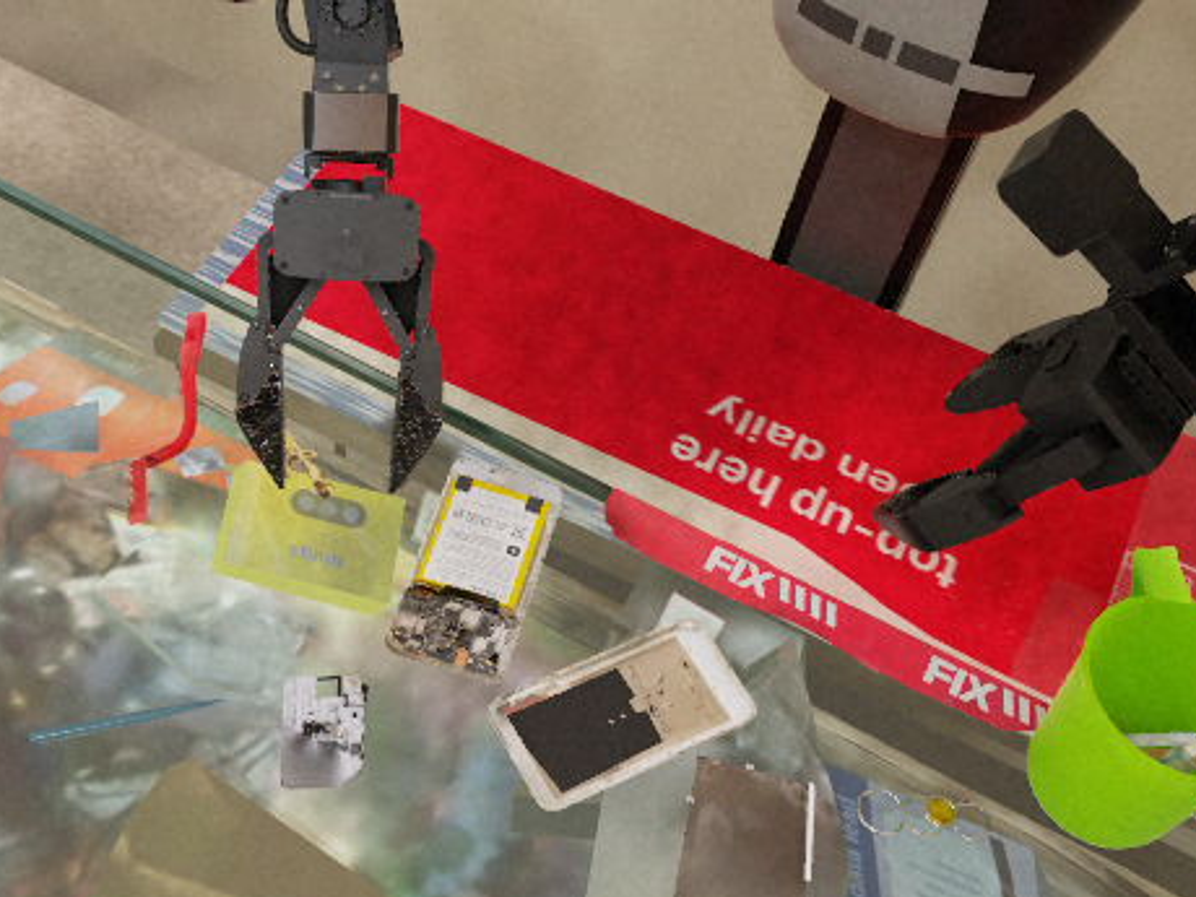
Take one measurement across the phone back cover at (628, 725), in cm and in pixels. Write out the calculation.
Actual span ≈ 8.0 cm
Endpoints: (596, 655), (648, 769)
Apparent span = √((648 - 596)² + (769 - 655)²) = 125 px
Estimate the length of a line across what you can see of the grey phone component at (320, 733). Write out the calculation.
Actual span ≈ 4.9 cm
Endpoints: (280, 733), (363, 733)
Apparent span = 363 - 280 = 83 px
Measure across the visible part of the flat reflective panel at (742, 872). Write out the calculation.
Actual span ≈ 7.5 cm
Endpoints: (678, 862), (805, 883)
Apparent span = √((805 - 678)² + (883 - 862)²) = 129 px
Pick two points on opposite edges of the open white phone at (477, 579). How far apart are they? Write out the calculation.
Actual span ≈ 7.7 cm
Endpoints: (416, 559), (530, 597)
Apparent span = √((530 - 416)² + (597 - 559)²) = 120 px
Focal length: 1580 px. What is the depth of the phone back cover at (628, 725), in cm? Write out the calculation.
Depth = focal length × actual span / apparent span = 1580 × 8.0 / 125 = 101.1 cm
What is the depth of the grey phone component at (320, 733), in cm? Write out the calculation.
Depth = focal length × actual span / apparent span = 1580 × 4.9 / 83 = 93.3 cm
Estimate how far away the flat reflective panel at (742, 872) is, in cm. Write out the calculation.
Depth = focal length × actual span / apparent span = 1580 × 7.5 / 129 = 91.9 cm
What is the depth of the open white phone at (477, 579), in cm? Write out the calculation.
Depth = focal length × actual span / apparent span = 1580 × 7.7 / 120 = 101.4 cm
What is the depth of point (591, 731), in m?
0.961
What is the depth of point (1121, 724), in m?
0.988
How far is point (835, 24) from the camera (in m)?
1.190
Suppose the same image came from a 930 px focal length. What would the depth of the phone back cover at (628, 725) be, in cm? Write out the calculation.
Depth = focal length × actual span / apparent span = 930 × 8.0 / 125 = 59.5 cm
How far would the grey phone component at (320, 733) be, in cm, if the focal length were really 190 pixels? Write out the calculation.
Depth = focal length × actual span / apparent span = 190 × 4.9 / 83 = 11.2 cm
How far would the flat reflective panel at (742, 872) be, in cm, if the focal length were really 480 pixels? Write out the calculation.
Depth = focal length × actual span / apparent span = 480 × 7.5 / 129 = 27.9 cm
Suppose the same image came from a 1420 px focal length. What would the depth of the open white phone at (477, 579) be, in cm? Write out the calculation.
Depth = focal length × actual span / apparent span = 1420 × 7.7 / 120 = 91.1 cm
